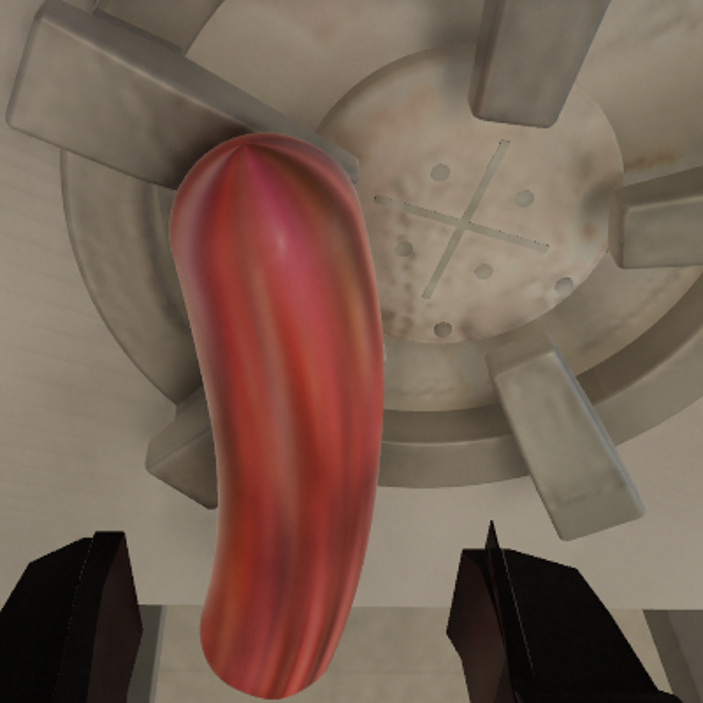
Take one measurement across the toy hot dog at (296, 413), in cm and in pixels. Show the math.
True span ~ 2.5 cm
Opposite edges: (211, 420), (382, 407)
Span in the image = sqrt((382 - 211)**2 + (420 - 407)**2) = 171 px
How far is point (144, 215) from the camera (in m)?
0.14
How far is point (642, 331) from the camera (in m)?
0.17
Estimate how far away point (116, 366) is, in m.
0.18
